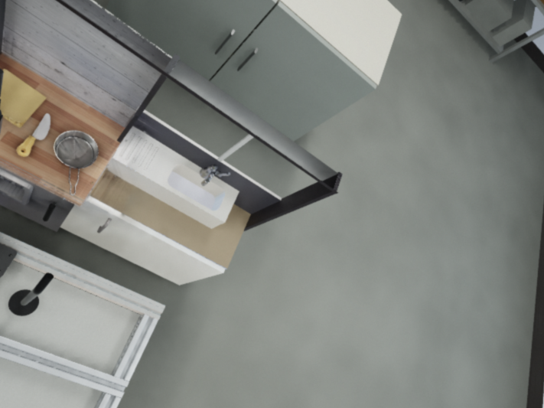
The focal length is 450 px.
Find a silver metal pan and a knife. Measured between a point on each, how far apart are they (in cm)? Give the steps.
Silver metal pan: pixel (72, 143), depth ≈ 115.7 cm
Knife: pixel (26, 146), depth ≈ 108.0 cm
Offset in the image plane ≈ 7.1 cm
Depth offset = 115.7 - 108.0 = 7.7 cm
Distance = √(offset in the image plane² + depth offset²) = √(7.1² + 7.7²) = 10.5 cm
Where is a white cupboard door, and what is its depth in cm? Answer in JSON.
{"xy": [134, 248], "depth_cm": 147.7}
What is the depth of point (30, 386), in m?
1.033
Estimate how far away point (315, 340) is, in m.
2.057
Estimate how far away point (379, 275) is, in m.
2.371
